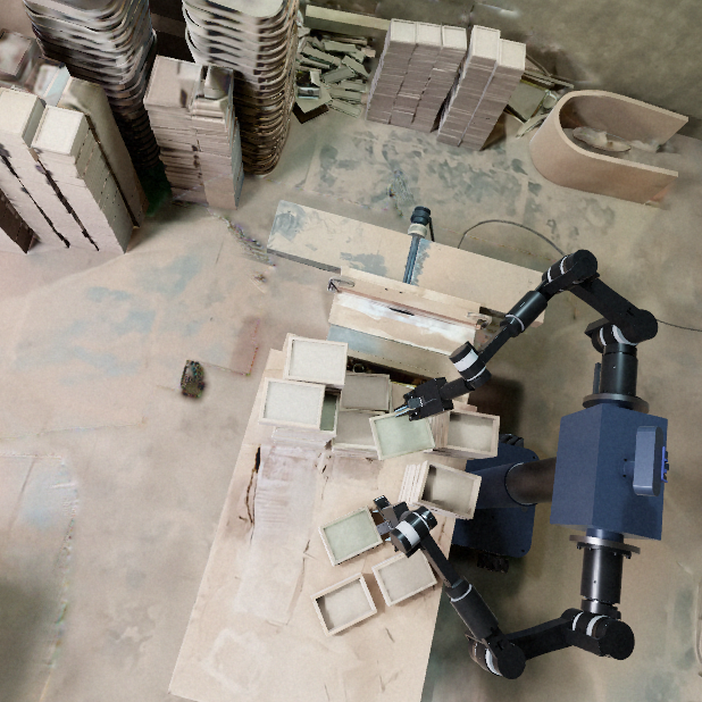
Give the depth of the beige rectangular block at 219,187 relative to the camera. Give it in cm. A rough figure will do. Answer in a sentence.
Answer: Its depth is about 293 cm.
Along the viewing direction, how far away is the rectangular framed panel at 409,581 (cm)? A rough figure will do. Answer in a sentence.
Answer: The rectangular framed panel at 409,581 sits about 196 cm away.
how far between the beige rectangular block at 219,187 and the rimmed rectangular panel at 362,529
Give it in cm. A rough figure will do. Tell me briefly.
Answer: Roughly 182 cm in a straight line.
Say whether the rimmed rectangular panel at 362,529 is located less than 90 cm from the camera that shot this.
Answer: no
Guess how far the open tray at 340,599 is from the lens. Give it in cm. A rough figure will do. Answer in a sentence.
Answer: It's 195 cm away.
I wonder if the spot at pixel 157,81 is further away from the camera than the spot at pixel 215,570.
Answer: yes
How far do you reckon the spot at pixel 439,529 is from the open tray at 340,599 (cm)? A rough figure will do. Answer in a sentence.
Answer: That's roughly 41 cm.
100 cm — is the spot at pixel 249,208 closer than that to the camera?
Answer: no
